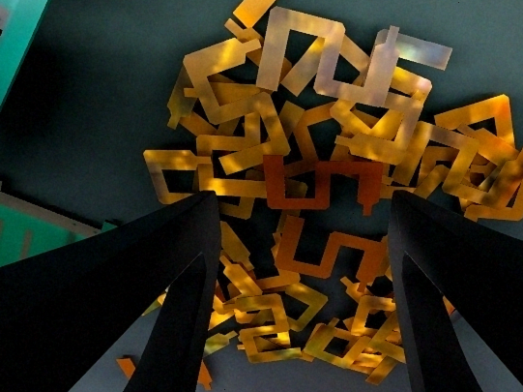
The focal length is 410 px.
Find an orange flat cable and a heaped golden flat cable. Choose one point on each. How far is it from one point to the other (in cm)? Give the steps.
Orange flat cable: pixel (366, 182), depth ≈ 9.9 cm
Heaped golden flat cable: pixel (223, 51), depth ≈ 8.6 cm
Gap across the image ≈ 4.2 cm
Depth gap = 9.9 - 8.6 = 1.3 cm
Distance = √(gap across the image² + depth gap²) = √(4.2² + 1.3²) = 4.4 cm
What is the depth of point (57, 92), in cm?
9.6
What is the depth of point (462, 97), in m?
0.095
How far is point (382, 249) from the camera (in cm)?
11.0
